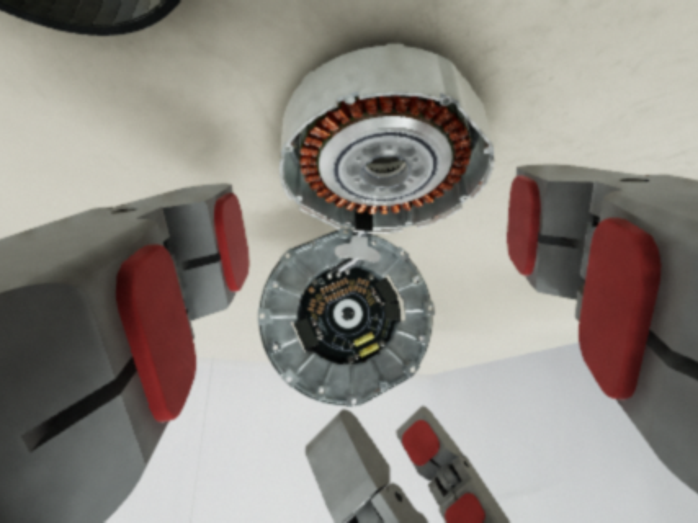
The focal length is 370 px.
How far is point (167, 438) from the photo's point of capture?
0.575m

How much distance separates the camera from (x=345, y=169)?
0.547 ft

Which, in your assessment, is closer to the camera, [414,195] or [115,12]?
[115,12]

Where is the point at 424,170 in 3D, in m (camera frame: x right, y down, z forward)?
(0.035, -0.042, 0.169)

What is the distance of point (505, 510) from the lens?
35.08 inches

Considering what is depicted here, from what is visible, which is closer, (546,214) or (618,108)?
(546,214)

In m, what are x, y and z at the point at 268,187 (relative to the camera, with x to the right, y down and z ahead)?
(-0.047, -0.044, 0.219)

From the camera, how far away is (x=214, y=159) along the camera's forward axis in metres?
0.197

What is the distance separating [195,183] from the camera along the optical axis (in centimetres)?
21.5

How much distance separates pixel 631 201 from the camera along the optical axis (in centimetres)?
6.3

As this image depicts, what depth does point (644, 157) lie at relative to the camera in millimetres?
198

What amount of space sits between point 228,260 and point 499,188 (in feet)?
0.576

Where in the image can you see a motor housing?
[376, 85]

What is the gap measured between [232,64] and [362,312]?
0.431ft

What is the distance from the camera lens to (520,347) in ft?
2.133

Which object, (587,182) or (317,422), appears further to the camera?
(317,422)

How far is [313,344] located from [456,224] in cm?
13.7

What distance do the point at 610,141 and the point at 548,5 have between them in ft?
0.311
